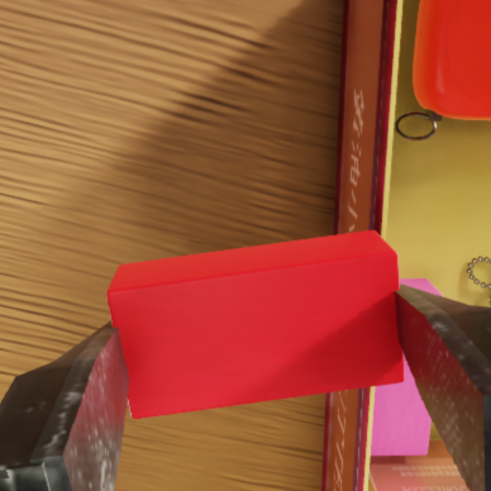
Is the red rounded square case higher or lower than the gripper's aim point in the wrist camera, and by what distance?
Up by 5.7 cm
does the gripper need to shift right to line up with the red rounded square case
Yes
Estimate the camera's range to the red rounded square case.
17.5 cm
